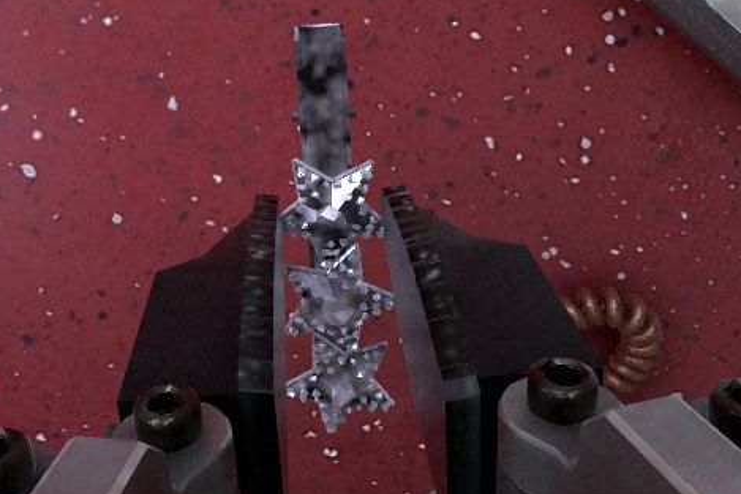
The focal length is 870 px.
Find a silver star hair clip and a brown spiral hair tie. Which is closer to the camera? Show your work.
Silver star hair clip: at (340, 284), depth: about 13.3 cm
Brown spiral hair tie: at (628, 319), depth: about 26.4 cm
Comparison: 13.3 < 26.4
Answer: silver star hair clip
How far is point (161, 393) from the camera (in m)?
0.07
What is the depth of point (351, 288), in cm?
13.4
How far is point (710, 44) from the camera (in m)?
0.25
